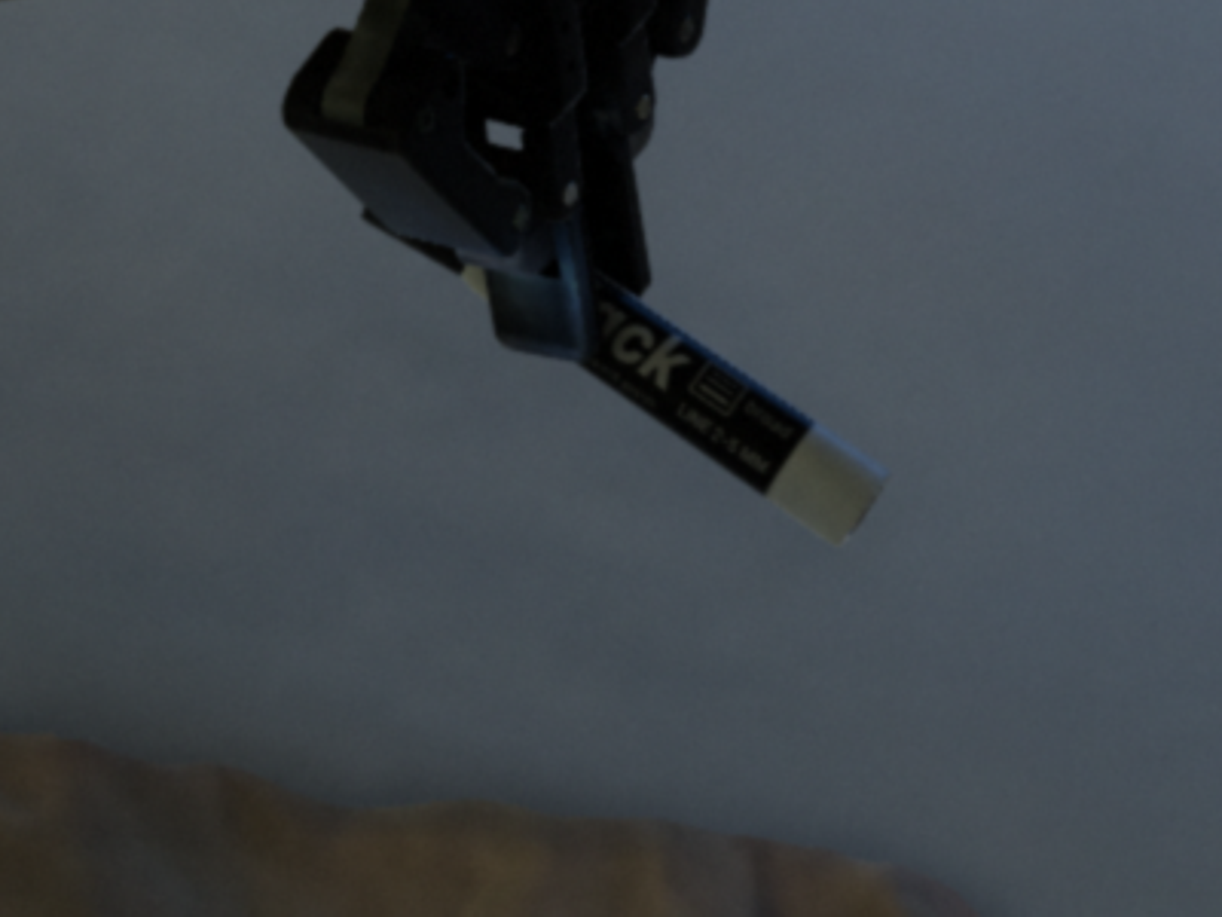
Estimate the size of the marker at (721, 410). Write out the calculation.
Physical span ≈ 6.2 cm
Edges: (605, 331), (867, 511)
Apparent span = √((867 - 605)² + (511 - 331)²) = 318 px
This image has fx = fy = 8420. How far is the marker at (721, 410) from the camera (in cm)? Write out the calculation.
Depth = focal length × physical span / apparent span = 8420 × 6.2 / 318 = 164.2 cm
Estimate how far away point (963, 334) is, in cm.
177.0
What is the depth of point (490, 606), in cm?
167.1
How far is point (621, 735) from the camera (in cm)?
165.0
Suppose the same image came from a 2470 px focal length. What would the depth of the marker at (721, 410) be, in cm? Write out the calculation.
Depth = focal length × physical span / apparent span = 2470 × 6.2 / 318 = 48.2 cm
